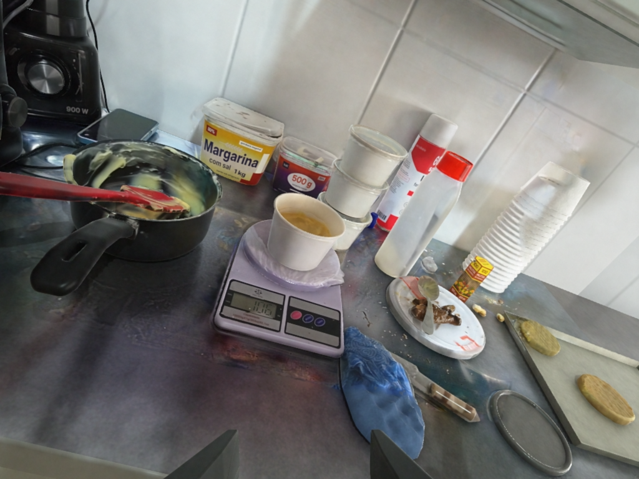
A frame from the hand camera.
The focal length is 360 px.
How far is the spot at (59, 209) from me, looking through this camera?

45.0 cm

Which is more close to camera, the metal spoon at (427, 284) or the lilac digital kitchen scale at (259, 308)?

the lilac digital kitchen scale

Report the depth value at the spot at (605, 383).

60.1 cm

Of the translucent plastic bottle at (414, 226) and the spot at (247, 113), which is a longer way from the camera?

the spot at (247, 113)

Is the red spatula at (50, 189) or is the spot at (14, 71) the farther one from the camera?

the spot at (14, 71)

